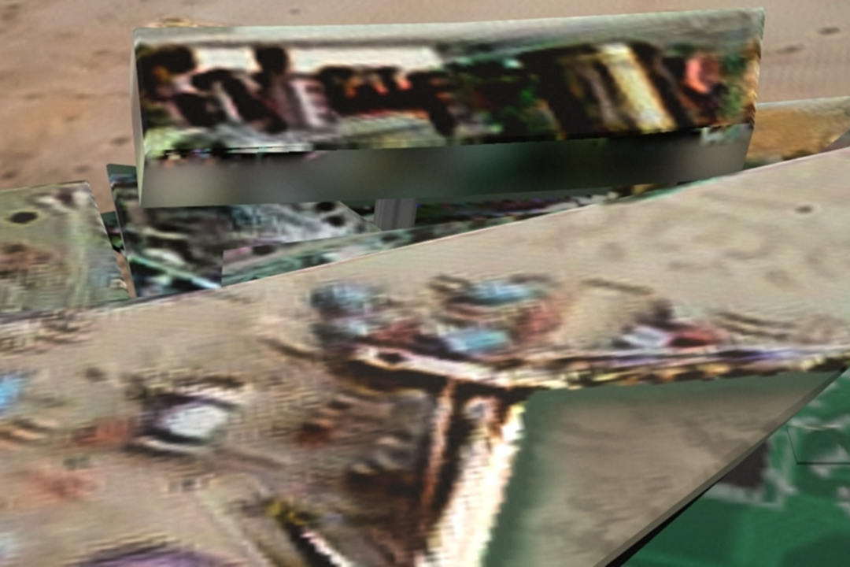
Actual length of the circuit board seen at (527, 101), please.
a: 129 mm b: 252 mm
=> a: 129 mm
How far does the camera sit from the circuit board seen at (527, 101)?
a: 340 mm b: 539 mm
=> b: 539 mm
